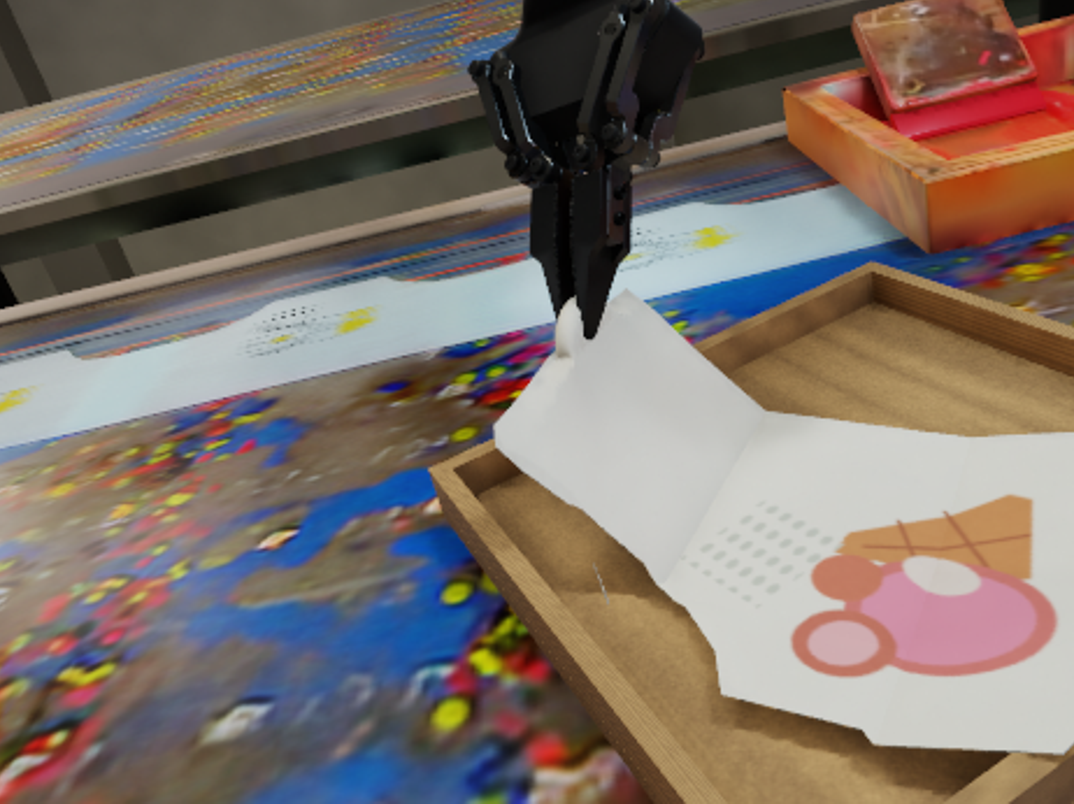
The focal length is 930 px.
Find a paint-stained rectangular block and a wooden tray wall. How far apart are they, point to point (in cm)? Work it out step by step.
Paint-stained rectangular block: at (965, 66), depth ≈ 66.2 cm
Wooden tray wall: at (1028, 786), depth ≈ 20.8 cm
Difference in the image plane ≈ 35.2 cm
Depth difference = 66.2 − 20.8 = 45.4 cm
Distance = √(difference in the image plane² + depth difference²) = √(35.2² + 45.4²) = 57.4 cm
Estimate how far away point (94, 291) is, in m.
0.813
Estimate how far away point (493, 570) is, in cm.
33.6
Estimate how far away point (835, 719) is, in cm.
24.3
